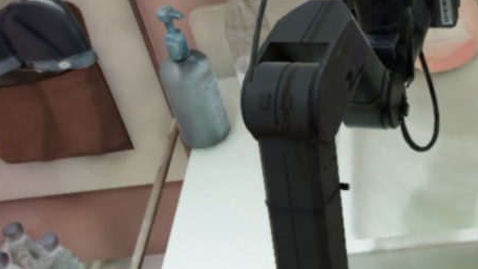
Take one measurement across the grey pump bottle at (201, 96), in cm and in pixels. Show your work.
Actual size ≈ 7.2 cm
Endpoints: (171, 108), (220, 90)
Size in the image = sqrt((220 - 171)^2 + (108 - 90)^2) = 52 px
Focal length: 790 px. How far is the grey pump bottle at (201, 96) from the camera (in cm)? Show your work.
Distance = focal length * actual size / size in the image = 790 * 7.2 / 52 = 109.4 cm
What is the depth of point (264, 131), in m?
0.61
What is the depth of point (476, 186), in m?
1.03
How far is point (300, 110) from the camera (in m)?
0.59
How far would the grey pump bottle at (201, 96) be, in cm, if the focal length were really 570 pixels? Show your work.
Distance = focal length * actual size / size in the image = 570 * 7.2 / 52 = 78.9 cm
